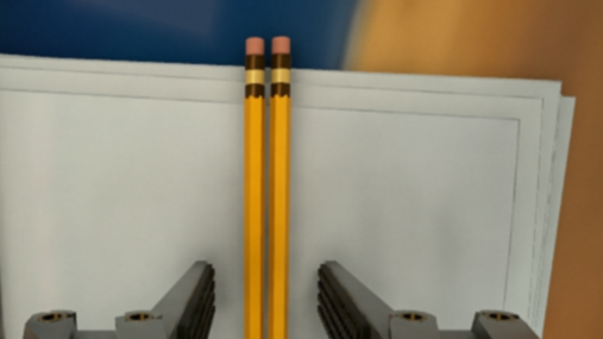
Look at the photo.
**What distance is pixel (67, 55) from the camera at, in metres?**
Approx. 0.18 m.

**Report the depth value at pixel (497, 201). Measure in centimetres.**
Approx. 19 cm.

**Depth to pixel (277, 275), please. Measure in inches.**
Approx. 7 in.

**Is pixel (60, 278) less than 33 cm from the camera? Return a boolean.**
True

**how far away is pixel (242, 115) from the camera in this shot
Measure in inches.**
Approx. 7 in.

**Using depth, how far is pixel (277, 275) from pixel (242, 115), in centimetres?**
Approx. 6 cm.

